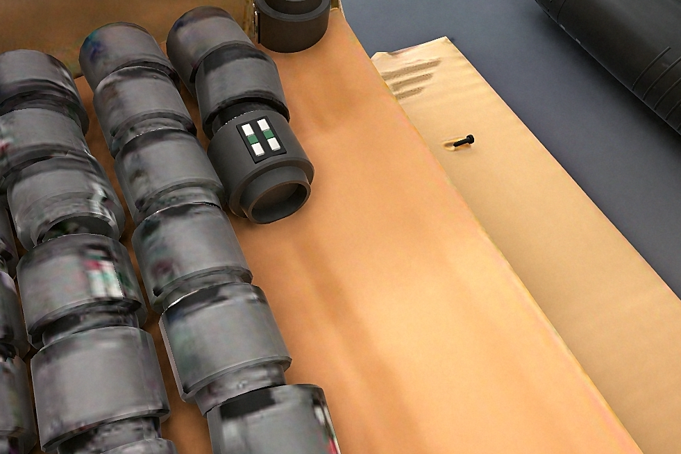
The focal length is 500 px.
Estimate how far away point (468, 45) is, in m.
0.250
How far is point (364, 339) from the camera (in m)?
0.132
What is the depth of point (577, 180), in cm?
21.1
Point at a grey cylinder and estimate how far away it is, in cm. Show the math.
Location: (223, 324)
Opposite edges: (171, 366), (276, 323)
Apparent size = √((276 - 171)² + (366 - 323)²) = 113 px
Actual size ≈ 2.6 cm
Distance from the camera = focal length × actual size / apparent size = 500 × 2.6 / 113 = 11.5 cm
